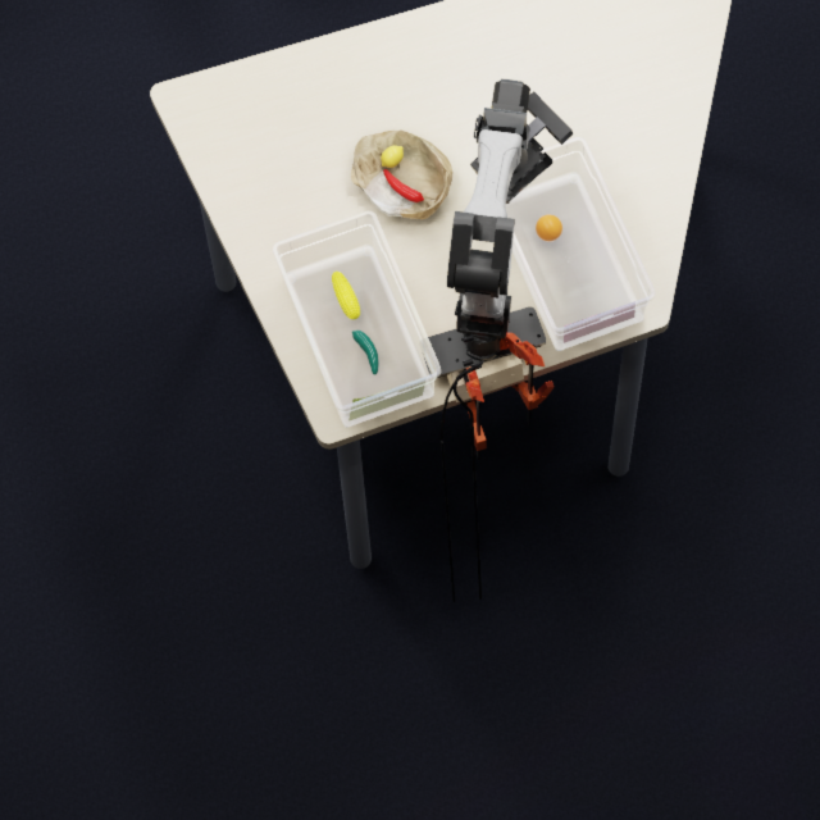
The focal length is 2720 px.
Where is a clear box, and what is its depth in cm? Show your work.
Location: (340, 369)
Edges: (322, 225), (397, 409)
Size in pixels = sqrt((397 - 322)^2 + (409 - 225)^2) = 199 px
Real size ≈ 32.9 cm
Distance = focal length * real size / size in pixels = 2720 * 32.9 / 199 = 449.7 cm
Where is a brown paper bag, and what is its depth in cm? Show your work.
Location: (422, 172)
Edges: (352, 166), (452, 181)
Size in pixels = sqrt((452 - 352)^2 + (181 - 166)^2) = 101 px
Real size ≈ 17.2 cm
Distance = focal length * real size / size in pixels = 2720 * 17.2 / 101 = 463.2 cm
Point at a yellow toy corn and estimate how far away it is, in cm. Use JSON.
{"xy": [352, 305], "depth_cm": 448.0}
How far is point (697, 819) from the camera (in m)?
4.911
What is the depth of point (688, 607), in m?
5.066
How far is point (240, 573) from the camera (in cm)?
511.1
